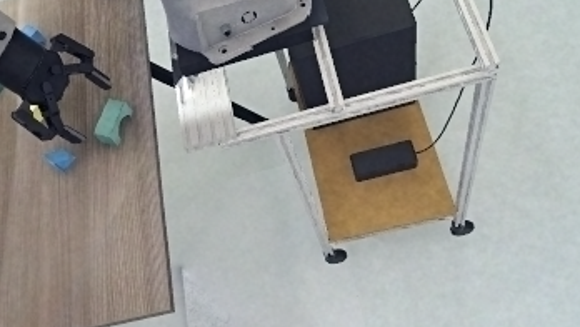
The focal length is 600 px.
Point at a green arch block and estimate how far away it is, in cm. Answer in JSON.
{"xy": [115, 107], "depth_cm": 89.5}
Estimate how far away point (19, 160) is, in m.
0.94
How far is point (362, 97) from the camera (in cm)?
85.3
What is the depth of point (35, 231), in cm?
88.1
